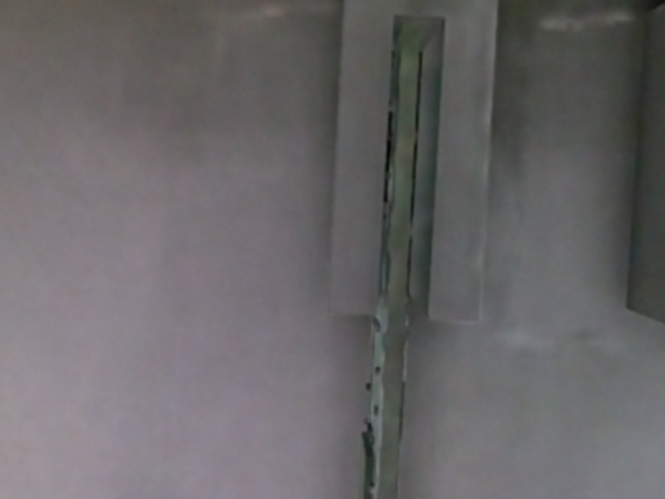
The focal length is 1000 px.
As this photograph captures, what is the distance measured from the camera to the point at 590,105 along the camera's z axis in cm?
12.3

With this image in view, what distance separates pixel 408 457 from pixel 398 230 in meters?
0.042

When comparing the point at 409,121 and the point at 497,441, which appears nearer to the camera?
the point at 409,121

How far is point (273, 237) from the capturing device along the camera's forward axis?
0.123m

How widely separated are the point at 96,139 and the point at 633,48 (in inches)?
2.59

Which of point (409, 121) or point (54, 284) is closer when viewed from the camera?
point (409, 121)

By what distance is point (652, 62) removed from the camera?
118mm

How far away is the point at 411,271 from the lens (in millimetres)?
121

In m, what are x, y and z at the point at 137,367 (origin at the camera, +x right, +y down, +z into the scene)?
(-0.024, 0.015, 0.124)

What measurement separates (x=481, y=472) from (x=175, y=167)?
0.175 feet

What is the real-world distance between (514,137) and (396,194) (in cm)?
3.5

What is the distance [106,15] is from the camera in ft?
0.400

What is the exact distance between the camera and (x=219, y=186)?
0.123 metres

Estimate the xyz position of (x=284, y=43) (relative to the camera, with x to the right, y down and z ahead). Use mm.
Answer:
(-6, -25, 122)

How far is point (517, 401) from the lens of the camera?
0.408 ft

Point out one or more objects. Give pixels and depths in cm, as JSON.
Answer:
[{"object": "green memory stick", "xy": [400, 116], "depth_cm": 9.3}]

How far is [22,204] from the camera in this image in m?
0.123
